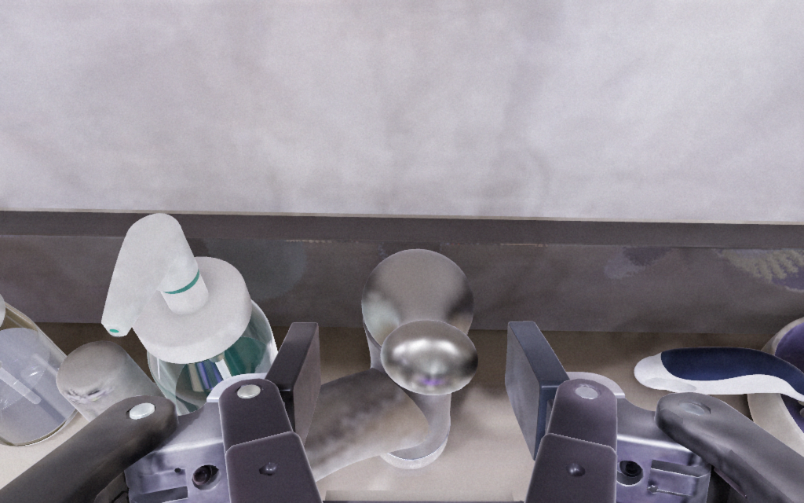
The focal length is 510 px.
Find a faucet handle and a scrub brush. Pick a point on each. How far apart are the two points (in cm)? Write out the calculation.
Faucet handle: pixel (403, 319), depth: about 16.6 cm
Scrub brush: pixel (751, 372), depth: about 30.3 cm
Difference in the image plane: about 21.2 cm
Depth difference = 30.3 - 16.6 = 13.7 cm
Distance = sqrt(difference in the image plane^2 + depth difference^2) = sqrt(21.2^2 + 13.7^2) = 25.2 cm
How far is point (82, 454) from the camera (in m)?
0.085
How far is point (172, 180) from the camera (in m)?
0.303
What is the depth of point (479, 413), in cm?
35.0
